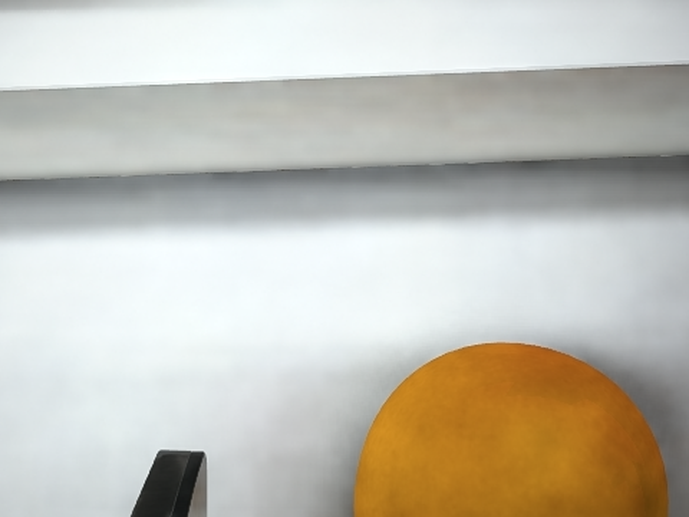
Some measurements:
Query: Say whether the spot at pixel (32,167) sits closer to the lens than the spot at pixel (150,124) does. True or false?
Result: false
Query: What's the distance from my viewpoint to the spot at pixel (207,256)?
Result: approximately 214 millimeters
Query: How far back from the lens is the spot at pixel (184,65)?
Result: approximately 122 millimeters
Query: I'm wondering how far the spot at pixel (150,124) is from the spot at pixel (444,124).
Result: approximately 45 millimeters
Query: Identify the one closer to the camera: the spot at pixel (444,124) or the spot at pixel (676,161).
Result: the spot at pixel (444,124)
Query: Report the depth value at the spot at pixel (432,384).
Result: approximately 180 millimeters
